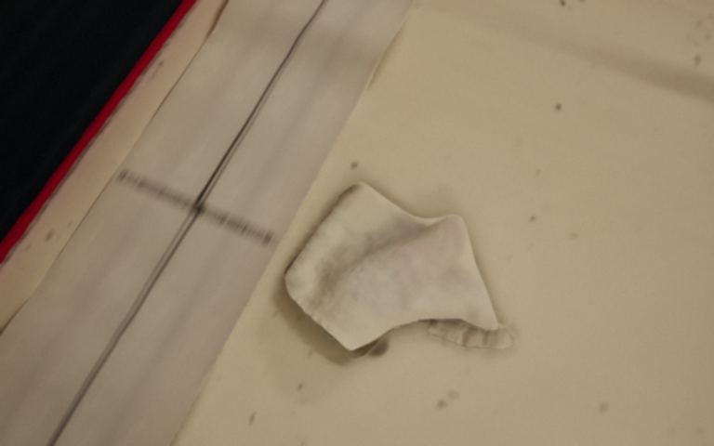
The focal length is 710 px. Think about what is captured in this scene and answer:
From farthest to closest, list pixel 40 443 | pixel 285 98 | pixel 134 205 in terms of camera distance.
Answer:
1. pixel 285 98
2. pixel 134 205
3. pixel 40 443

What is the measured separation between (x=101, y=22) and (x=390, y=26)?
0.830 feet

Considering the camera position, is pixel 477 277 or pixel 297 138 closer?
pixel 477 277

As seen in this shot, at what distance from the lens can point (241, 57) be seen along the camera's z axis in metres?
0.628

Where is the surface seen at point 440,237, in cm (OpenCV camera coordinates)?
(6.0, 1.0, 51.4)

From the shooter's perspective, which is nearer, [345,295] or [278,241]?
[345,295]

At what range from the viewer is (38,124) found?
574 millimetres

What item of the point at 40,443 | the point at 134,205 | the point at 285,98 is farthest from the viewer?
the point at 285,98

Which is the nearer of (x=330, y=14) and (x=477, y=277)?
(x=477, y=277)

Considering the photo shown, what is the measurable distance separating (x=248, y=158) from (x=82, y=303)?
171 millimetres

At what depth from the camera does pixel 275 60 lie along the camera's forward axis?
626 millimetres

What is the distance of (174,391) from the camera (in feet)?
1.642

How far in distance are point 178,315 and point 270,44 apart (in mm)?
257

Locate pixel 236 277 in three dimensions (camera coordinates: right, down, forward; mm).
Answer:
(-92, 41, 539)

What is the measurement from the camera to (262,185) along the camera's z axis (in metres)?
0.573

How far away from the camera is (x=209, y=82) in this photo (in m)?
0.618

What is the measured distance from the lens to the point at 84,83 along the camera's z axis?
0.590 m

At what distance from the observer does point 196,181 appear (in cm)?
57.6

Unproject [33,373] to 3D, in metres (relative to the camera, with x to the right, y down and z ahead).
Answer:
(-0.232, 0.108, 0.509)

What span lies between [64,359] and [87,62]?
250 mm

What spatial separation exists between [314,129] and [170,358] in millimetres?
218

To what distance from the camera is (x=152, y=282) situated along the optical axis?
539mm

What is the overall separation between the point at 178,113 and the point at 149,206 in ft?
0.294
